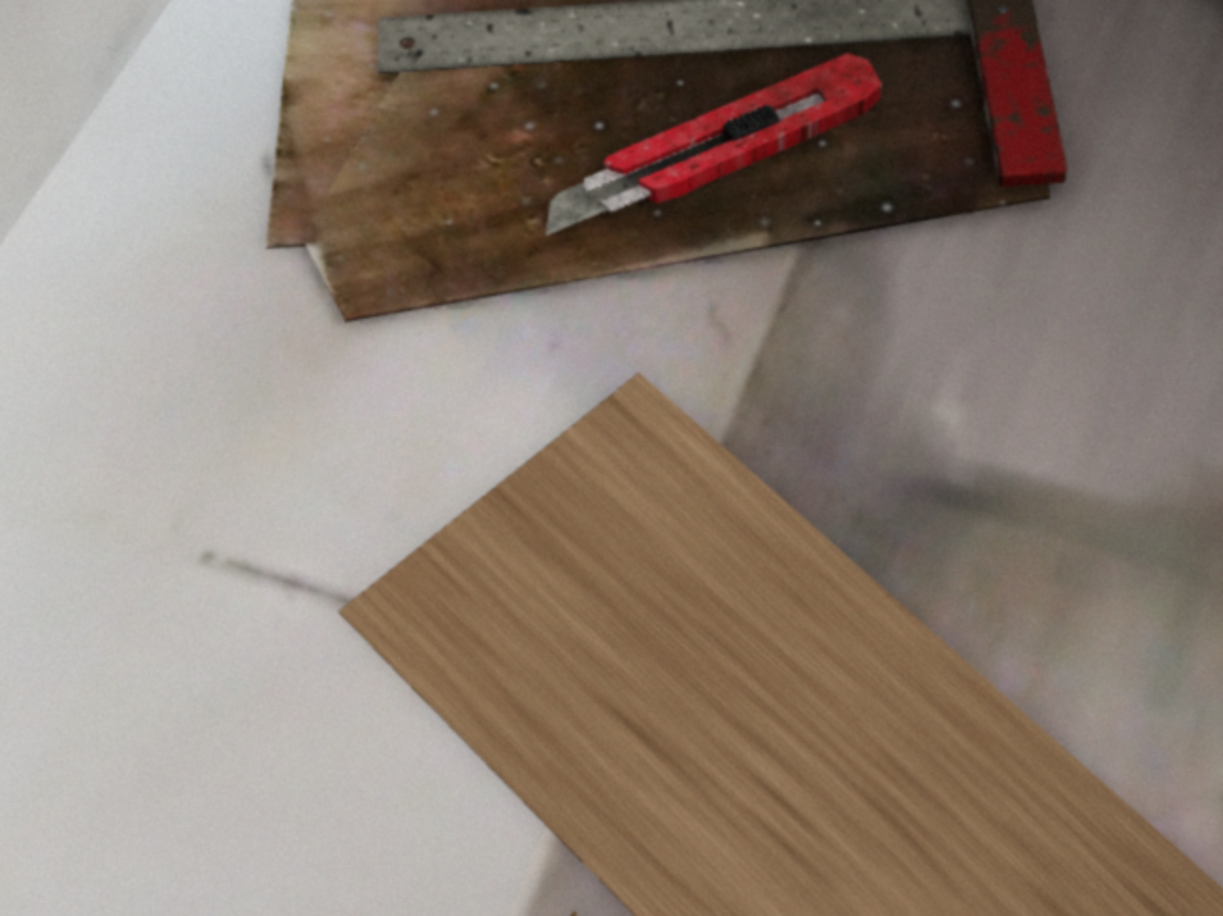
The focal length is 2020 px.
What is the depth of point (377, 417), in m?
0.820
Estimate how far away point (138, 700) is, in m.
0.752
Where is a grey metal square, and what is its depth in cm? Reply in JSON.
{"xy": [1003, 66], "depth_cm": 91.0}
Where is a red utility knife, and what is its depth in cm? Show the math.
Position in the image: (683, 163)
Endpoints: (548, 216), (878, 75)
Size in the image = √((878 − 548)² + (216 − 75)²) = 359 px
Real size ≈ 16.1 cm
Distance from the camera = focal length × real size ÷ size in the image = 2020 × 16.1 ÷ 359 = 90.6 cm
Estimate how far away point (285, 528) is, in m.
0.792
